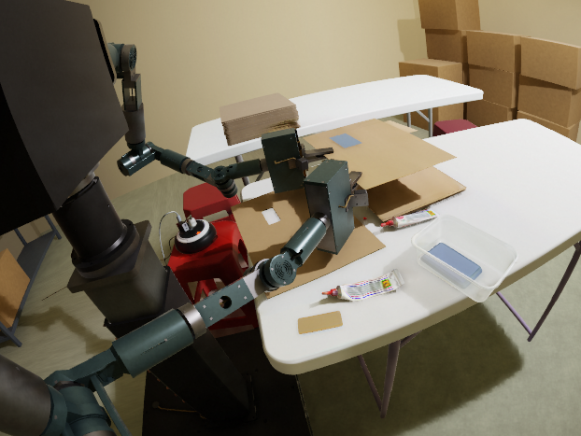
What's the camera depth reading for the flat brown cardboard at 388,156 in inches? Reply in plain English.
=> Estimated at 26.3 in.
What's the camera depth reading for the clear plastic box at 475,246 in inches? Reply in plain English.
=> Estimated at 19.4 in.
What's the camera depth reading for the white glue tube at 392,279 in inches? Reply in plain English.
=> Estimated at 19.7 in.
